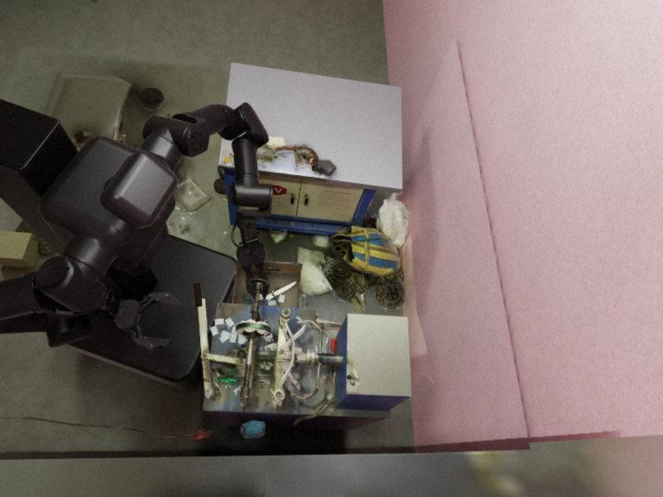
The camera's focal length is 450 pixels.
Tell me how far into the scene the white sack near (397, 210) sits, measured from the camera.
2.23 metres.
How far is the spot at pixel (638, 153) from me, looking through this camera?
0.89 metres.
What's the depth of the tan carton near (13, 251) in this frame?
2.09 metres.
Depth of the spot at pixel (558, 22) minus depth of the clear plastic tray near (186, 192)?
-1.30 metres.
